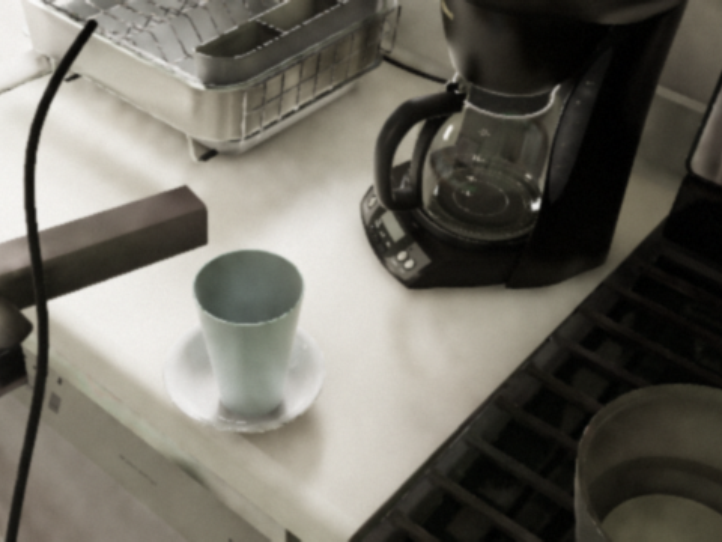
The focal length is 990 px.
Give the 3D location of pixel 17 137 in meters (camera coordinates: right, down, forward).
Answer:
(-0.393, -0.152, 1.135)

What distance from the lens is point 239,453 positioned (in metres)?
0.827

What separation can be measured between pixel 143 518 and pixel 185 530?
0.106 meters

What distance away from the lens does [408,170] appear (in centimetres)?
106.0

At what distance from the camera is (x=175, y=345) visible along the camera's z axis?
0.862m

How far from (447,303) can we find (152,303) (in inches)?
11.28

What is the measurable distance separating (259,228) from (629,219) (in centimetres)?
41.1

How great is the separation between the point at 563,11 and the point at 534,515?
1.356 feet

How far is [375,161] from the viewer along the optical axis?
0.941 meters

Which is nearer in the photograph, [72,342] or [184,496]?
[72,342]

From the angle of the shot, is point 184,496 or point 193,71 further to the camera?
point 193,71

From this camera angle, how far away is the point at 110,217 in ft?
1.494

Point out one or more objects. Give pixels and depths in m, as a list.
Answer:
- dish rack (276, 91): 1.088 m
- stove grate (415, 508): 0.760 m
- grey-green cup (259, 348): 0.776 m

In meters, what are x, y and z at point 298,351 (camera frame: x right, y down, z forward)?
(-0.056, 0.072, 0.883)

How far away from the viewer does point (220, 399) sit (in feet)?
2.828

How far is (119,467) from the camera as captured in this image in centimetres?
102.6

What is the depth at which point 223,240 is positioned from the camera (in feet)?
3.367

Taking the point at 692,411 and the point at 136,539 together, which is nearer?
the point at 692,411
